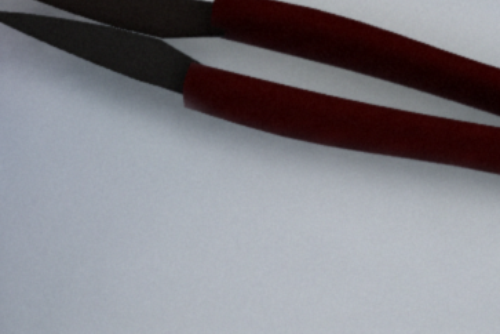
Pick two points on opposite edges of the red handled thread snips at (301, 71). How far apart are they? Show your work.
Physical size ≈ 2.3 cm
Edges: (285, 137), (317, 9)
Size in the image = √((317 - 285)² + (137 - 9)²) = 132 px
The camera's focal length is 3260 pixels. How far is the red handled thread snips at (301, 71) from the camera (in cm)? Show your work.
Distance from the camera = focal length × physical size / size in the image = 3260 × 2.3 / 132 = 56.8 cm
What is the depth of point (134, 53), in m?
0.555
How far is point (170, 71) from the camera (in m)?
0.553
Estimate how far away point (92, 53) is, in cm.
55.5
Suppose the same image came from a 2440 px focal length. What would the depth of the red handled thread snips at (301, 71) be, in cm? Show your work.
Distance from the camera = focal length × physical size / size in the image = 2440 × 2.3 / 132 = 42.5 cm
